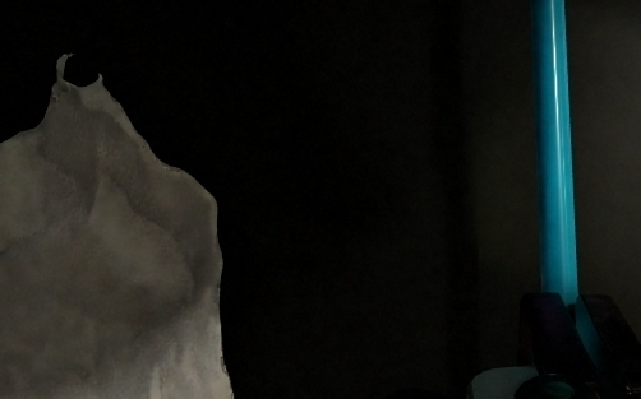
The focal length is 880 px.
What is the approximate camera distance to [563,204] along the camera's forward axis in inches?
6.67

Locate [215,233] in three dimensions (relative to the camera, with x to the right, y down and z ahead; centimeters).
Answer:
(-2.3, 0.8, 19.6)

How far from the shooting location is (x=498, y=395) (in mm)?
132

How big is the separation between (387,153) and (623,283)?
65mm

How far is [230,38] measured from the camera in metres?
0.23

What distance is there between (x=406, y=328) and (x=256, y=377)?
0.124 feet

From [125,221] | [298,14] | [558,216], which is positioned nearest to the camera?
[558,216]

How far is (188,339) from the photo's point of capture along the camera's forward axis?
19.3cm

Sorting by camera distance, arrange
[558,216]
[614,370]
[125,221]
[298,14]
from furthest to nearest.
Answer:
[298,14] → [125,221] → [558,216] → [614,370]

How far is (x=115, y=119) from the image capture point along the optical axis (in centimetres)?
19.9

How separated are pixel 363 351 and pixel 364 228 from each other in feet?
0.10

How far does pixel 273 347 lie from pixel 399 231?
0.04 metres

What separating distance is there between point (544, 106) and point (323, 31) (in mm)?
72

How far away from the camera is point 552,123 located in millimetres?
173

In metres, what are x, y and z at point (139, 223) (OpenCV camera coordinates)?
(-0.041, 0.006, 0.203)

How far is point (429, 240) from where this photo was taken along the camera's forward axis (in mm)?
211

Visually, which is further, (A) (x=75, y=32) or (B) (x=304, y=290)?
(A) (x=75, y=32)

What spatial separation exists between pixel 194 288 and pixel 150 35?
0.07 meters

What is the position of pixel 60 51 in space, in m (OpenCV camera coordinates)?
(-0.067, -0.038, 0.232)

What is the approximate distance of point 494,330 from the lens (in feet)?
0.67

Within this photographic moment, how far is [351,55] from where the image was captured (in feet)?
0.73

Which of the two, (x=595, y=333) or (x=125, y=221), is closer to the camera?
(x=595, y=333)
